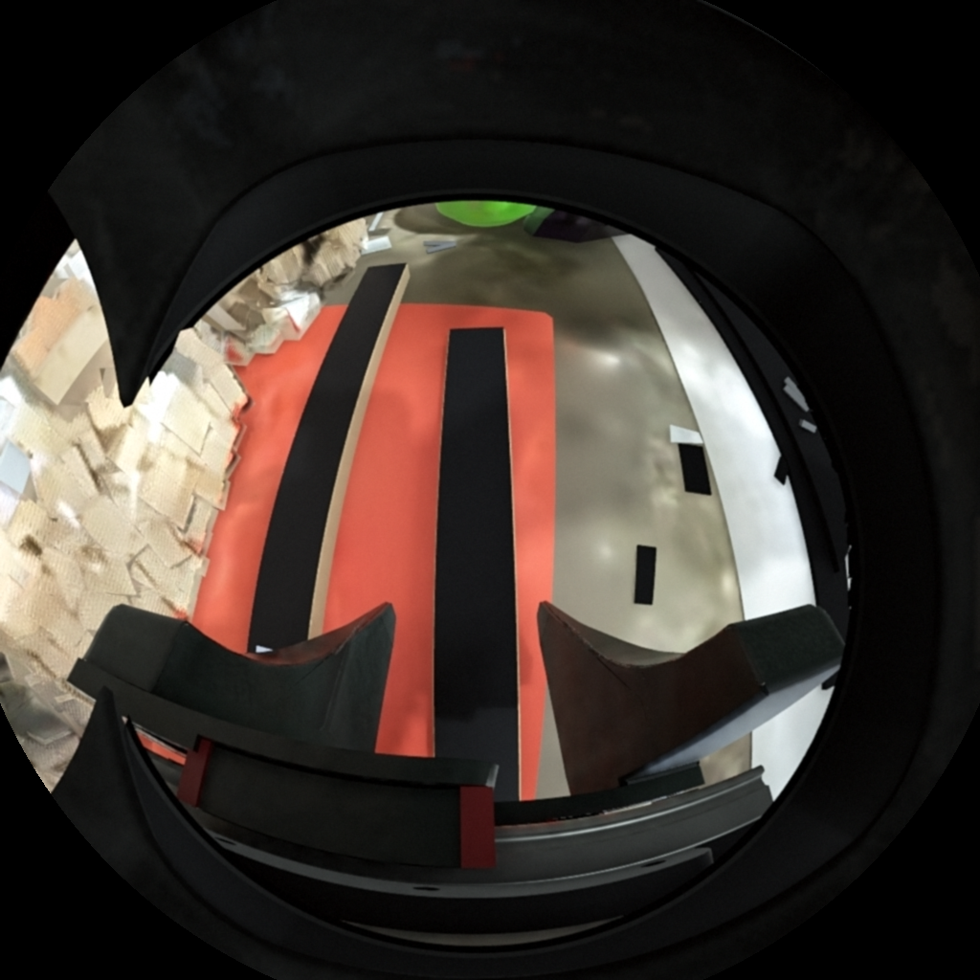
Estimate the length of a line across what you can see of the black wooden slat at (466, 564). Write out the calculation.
Actual size ≈ 3.9 cm
Endpoints: (434, 565), (515, 563)
Size in pixels = sqrt((515 - 434)^2 + (565 - 563)^2) = 81 px
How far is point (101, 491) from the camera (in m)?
0.113
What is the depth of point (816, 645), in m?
0.030
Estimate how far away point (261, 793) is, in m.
0.021
